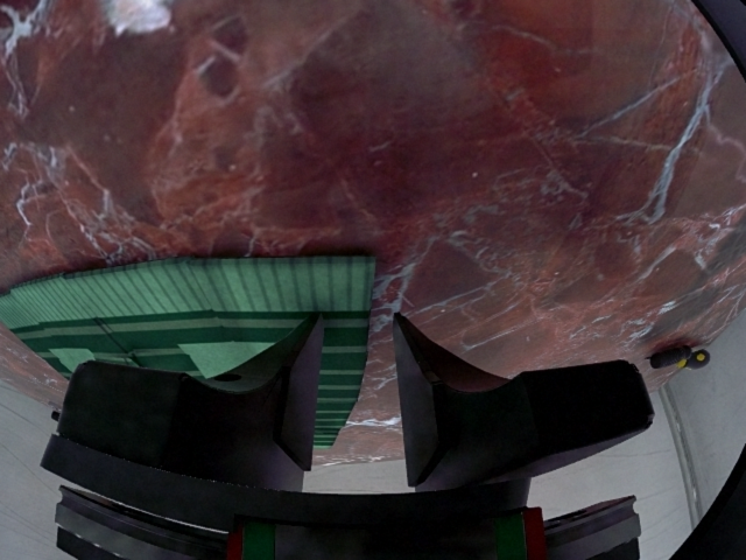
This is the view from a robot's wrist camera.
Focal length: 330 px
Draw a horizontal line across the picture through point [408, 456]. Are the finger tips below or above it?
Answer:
Above
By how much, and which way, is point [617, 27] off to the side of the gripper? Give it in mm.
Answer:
Right by 75 millimetres
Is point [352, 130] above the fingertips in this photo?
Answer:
Yes
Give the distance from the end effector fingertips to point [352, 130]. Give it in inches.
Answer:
3.1 inches
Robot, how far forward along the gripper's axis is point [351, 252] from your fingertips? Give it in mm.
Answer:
5 millimetres
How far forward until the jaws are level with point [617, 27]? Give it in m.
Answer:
0.007 metres
